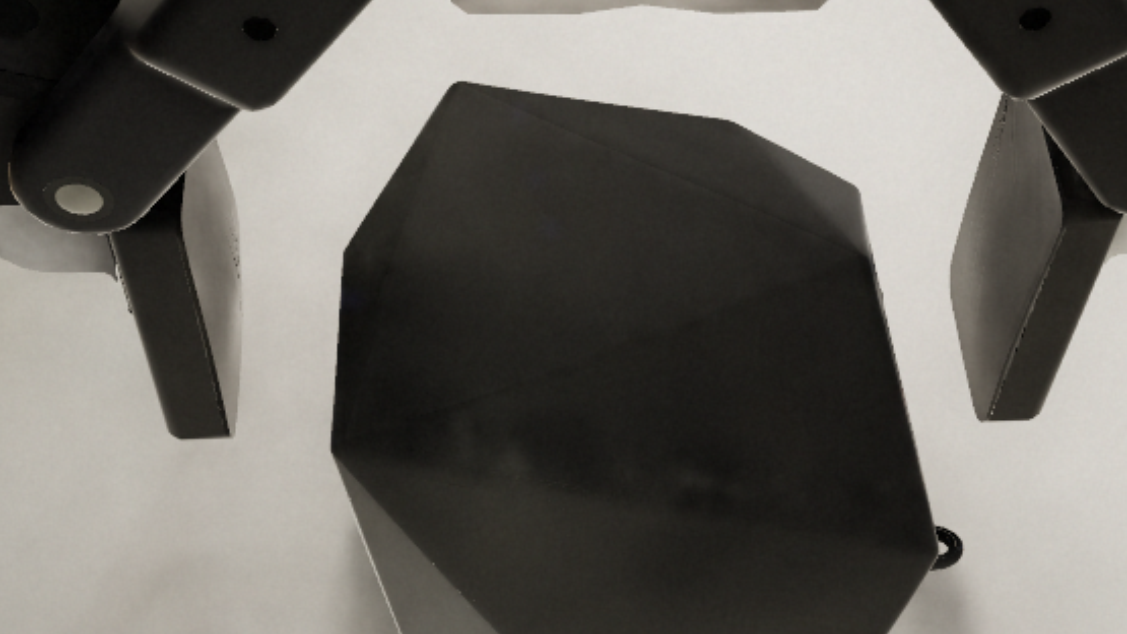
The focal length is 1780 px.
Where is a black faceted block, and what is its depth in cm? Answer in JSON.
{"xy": [526, 342], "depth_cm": 17.3}
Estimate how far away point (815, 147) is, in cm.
25.8
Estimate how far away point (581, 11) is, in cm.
14.3
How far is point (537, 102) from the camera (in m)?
0.191
